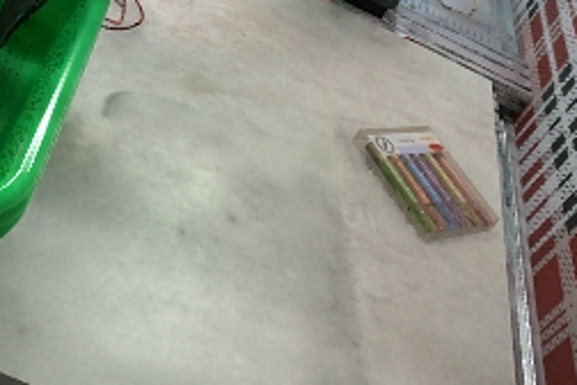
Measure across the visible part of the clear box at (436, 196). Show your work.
True span ≈ 14.0 cm
Edge pixels: (385, 128), (465, 235)
Span in pixels = √((465 − 385)² + (235 − 128)²) = 134 px
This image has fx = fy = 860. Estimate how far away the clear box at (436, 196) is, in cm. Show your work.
Depth = focal length × true span / span in pixels = 860 × 14.0 / 134 = 89.9 cm
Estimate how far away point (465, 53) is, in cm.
115.4
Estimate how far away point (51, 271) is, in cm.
63.9
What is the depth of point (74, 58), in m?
0.608
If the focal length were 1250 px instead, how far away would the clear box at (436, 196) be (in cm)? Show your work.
Depth = focal length × true span / span in pixels = 1250 × 14.0 / 134 = 130.6 cm
